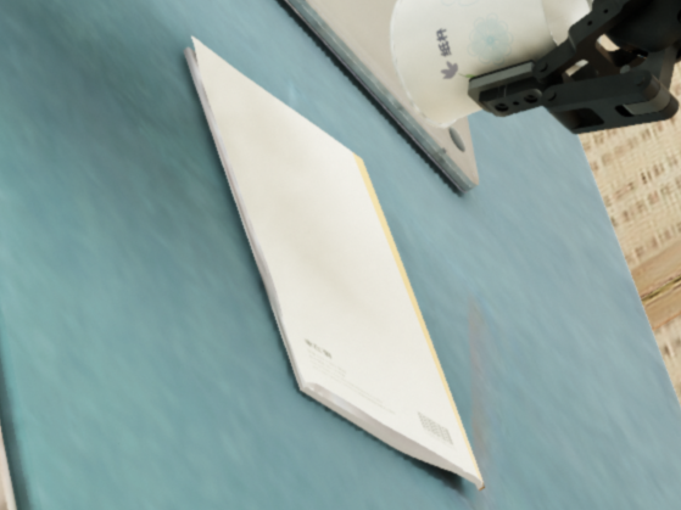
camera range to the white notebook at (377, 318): 1.5 metres
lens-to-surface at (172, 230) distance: 1.4 metres
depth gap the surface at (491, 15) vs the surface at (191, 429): 0.2 metres
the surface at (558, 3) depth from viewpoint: 1.5 metres
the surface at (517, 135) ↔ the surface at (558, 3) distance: 0.5 metres
